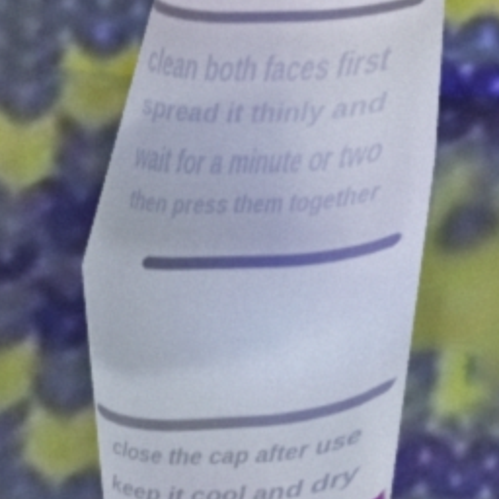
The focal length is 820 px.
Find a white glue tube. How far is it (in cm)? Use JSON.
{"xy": [227, 174], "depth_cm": 10.0}
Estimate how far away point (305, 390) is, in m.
0.105
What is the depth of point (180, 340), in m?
0.103
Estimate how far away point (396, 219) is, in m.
0.106
